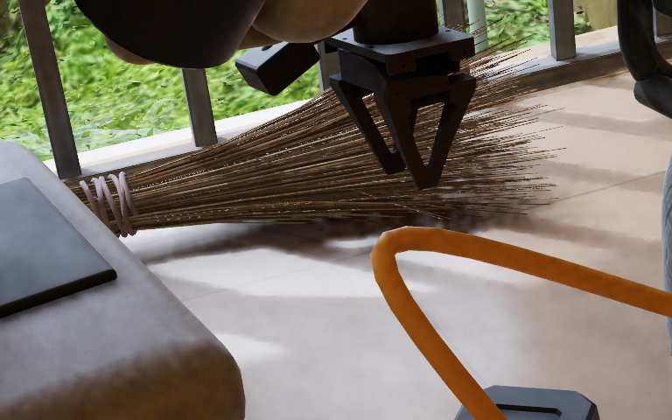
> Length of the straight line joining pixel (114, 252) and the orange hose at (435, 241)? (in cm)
Around 27.4 centimetres, point to point.
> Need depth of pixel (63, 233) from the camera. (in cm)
About 116.5 centimetres.
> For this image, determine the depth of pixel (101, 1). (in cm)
Maybe 71.7 centimetres.
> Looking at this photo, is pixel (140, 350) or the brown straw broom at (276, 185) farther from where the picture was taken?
The brown straw broom at (276, 185) is the more distant one.
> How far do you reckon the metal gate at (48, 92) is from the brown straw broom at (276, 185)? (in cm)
Just about 27.6 centimetres.
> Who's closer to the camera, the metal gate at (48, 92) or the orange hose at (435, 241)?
the orange hose
